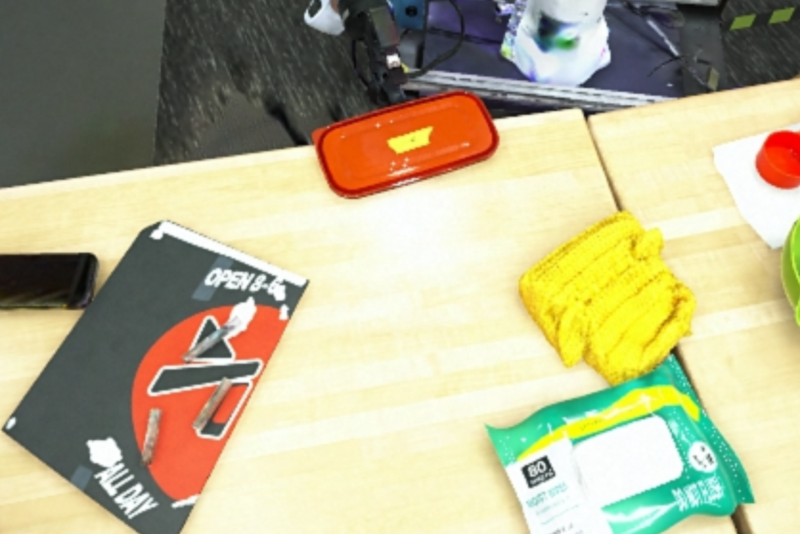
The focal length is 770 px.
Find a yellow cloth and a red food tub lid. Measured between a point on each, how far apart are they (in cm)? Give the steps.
Yellow cloth: at (615, 288), depth: about 90.1 cm
Red food tub lid: at (456, 131), depth: about 103.0 cm
Offset in the image plane: about 26.5 cm
Depth offset = 103.0 - 90.1 = 12.9 cm
Distance = sqrt(offset in the image plane^2 + depth offset^2) = sqrt(26.5^2 + 12.9^2) = 29.5 cm
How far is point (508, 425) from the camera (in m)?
0.850
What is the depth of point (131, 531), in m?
0.778
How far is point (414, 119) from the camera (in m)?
1.036
